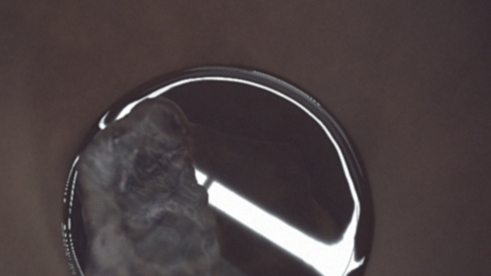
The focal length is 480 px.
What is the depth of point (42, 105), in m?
0.08
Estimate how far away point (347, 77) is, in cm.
8.9
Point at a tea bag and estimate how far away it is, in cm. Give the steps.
Location: (145, 207)
Edges: (82, 205), (207, 192)
Size in pixels = √((207 − 82)² + (205 − 192)²) = 126 px
True size ≈ 2.4 cm
Distance from the camera = focal length × true size / size in pixels = 480 × 2.4 / 126 = 9.1 cm
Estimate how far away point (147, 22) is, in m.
0.09
